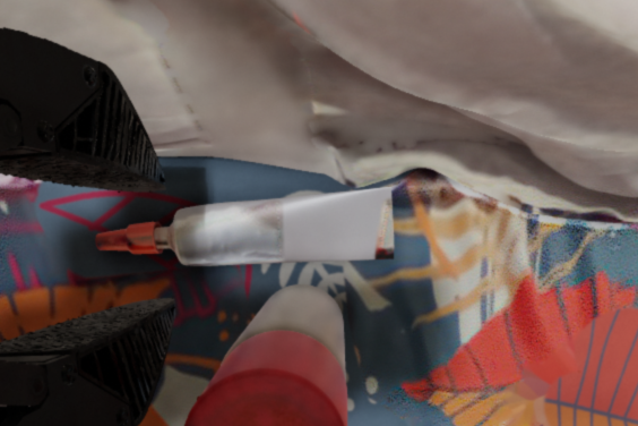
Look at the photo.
**Question:** What is the real-world size of the glue tube seen at (x=281, y=240) at its longest? (Unit: centimetres)
**Answer:** Roughly 10.1 centimeters.

**Question:** Width of the glue tube seen at (x=281, y=240) please. (Unit: centimetres)
**Answer:** Looks like 2.8 centimeters.

